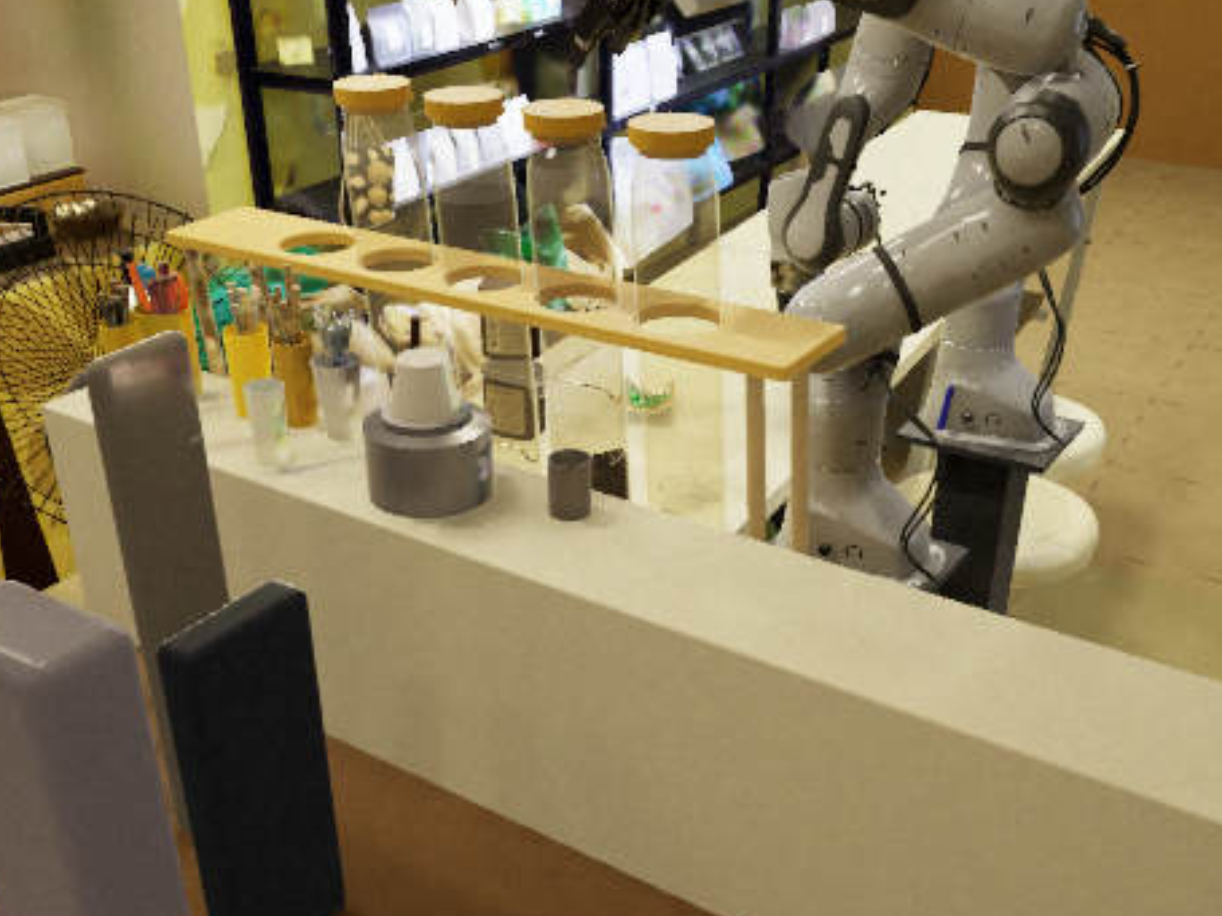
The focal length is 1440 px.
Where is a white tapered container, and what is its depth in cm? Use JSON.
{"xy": [414, 404], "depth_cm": 152.7}
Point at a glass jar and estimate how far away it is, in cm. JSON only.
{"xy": [565, 189], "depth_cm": 154.4}
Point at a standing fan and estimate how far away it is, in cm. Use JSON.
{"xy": [17, 342], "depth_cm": 250.8}
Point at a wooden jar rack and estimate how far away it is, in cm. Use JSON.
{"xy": [248, 232], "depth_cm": 189.7}
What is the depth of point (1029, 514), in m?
2.761
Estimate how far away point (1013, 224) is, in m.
1.561
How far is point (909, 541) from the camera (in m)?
1.836
